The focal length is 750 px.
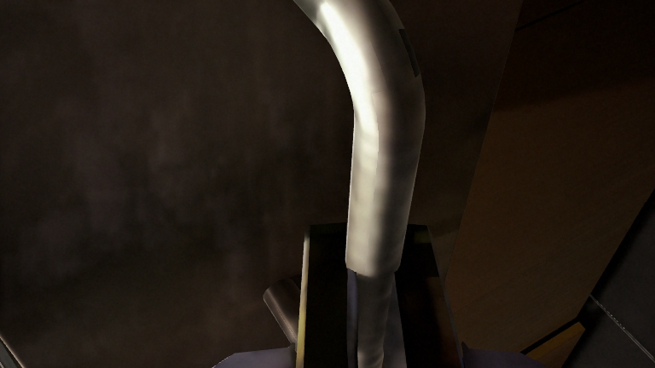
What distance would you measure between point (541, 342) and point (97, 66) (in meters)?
1.432

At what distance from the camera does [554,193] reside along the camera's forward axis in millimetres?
901

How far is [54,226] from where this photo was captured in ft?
0.374

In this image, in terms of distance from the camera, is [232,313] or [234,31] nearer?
[234,31]

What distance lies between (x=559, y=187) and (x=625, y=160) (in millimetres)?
120

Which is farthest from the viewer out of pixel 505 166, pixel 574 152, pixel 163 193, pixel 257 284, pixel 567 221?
pixel 567 221

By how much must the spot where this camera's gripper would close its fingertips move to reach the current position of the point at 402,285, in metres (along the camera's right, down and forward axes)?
(0.004, -0.001, -0.019)

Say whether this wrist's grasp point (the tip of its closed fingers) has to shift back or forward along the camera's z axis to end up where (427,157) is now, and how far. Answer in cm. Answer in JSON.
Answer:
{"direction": "forward", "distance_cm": 4.1}

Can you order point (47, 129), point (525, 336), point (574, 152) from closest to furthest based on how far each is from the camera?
point (47, 129) → point (574, 152) → point (525, 336)

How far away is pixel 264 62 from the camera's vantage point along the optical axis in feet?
0.372

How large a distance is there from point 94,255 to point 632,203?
42.82 inches

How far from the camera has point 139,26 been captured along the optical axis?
9.6cm

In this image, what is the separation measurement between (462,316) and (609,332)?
23.66 inches

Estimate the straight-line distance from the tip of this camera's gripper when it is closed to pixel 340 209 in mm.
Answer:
38

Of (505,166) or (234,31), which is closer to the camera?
(234,31)

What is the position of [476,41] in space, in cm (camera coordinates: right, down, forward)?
(2.8, -2.7, 14.0)

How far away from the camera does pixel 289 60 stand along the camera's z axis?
0.116 metres

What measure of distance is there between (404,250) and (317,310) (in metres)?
0.019

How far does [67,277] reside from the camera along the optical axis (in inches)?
4.91

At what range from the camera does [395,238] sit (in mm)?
96

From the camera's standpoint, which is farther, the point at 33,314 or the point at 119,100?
the point at 33,314

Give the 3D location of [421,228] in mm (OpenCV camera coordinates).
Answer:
(14, 7, 114)

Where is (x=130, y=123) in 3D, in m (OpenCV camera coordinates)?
(-0.028, -0.009, 0.107)

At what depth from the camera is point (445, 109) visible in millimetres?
152

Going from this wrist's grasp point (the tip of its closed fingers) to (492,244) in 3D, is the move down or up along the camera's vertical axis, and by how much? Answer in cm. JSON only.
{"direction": "down", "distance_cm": 6.0}

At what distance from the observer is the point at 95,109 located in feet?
0.335

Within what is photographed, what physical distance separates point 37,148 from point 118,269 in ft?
0.116
